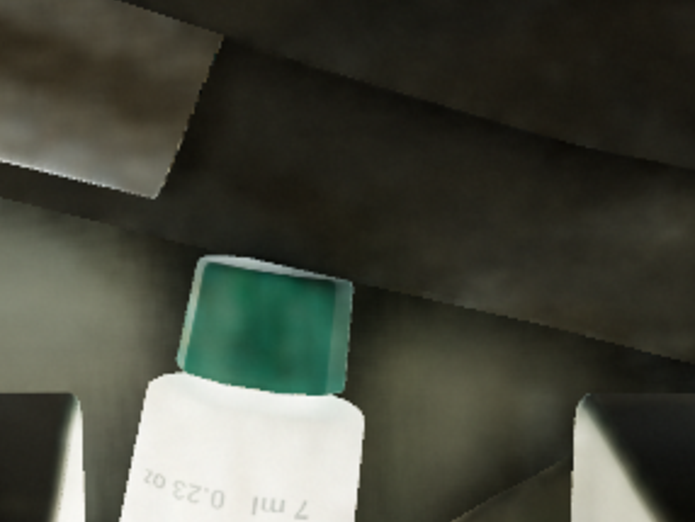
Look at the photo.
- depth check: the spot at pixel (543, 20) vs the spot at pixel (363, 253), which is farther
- The spot at pixel (363, 253)
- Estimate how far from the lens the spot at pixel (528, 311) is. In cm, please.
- Around 12.6 cm
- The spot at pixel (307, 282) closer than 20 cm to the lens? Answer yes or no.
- Yes
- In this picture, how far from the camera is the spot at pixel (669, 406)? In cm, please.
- Around 9.9 cm
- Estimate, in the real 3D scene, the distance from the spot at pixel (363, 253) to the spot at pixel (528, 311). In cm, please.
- Around 1.2 cm
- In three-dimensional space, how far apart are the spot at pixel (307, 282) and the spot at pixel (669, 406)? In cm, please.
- Around 3.4 cm
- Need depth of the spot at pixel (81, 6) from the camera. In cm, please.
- Around 11.7 cm
